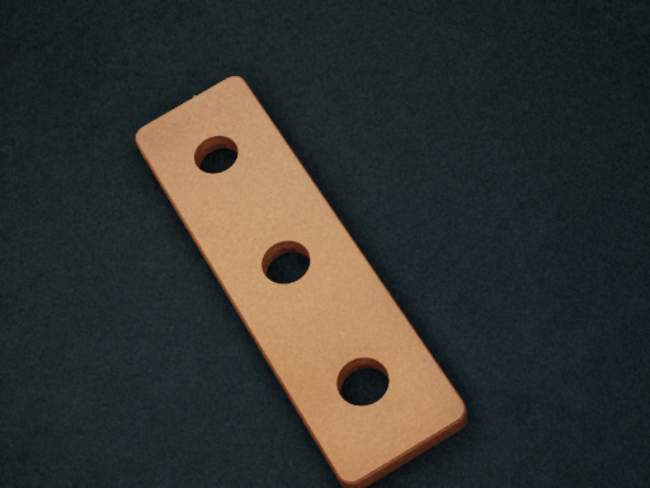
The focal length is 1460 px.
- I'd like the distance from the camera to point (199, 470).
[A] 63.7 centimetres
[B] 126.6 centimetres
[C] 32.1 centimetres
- [C]
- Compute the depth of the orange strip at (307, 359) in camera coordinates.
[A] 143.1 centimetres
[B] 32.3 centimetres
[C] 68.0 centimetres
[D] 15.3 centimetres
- [B]
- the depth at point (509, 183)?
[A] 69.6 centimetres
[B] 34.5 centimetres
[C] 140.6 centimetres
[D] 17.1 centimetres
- [B]
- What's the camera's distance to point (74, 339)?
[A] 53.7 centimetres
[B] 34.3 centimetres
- [B]
